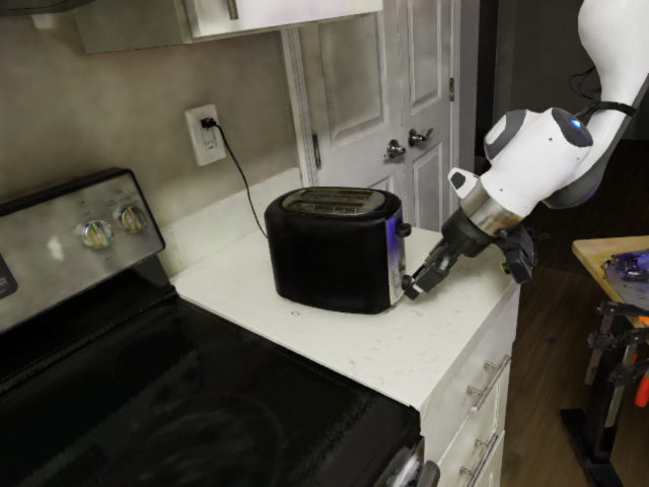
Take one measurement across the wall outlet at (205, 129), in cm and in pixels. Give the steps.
Physical size: about 12.4 cm
Edge pixels: (199, 106), (213, 161)
Size in the image = sqrt((213 - 199)^2 + (161 - 106)^2) = 57 px
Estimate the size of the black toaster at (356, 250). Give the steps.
Physical size: about 24.1 cm
Edge pixels: (269, 250), (405, 250)
Size in the image = 405 - 269 = 136 px
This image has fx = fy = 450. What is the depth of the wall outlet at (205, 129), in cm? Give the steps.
Depth = focal length * physical size / size in the image = 450 * 12.4 / 57 = 97.9 cm
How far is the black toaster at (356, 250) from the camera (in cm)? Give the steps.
Depth = focal length * physical size / size in the image = 450 * 24.1 / 136 = 79.7 cm
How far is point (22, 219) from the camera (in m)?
0.678
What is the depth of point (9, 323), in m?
0.661
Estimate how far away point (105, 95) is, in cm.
83.7
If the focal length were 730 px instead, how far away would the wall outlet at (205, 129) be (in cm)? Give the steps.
Depth = focal length * physical size / size in the image = 730 * 12.4 / 57 = 158.8 cm
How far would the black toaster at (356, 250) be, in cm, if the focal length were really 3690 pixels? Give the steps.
Depth = focal length * physical size / size in the image = 3690 * 24.1 / 136 = 653.9 cm
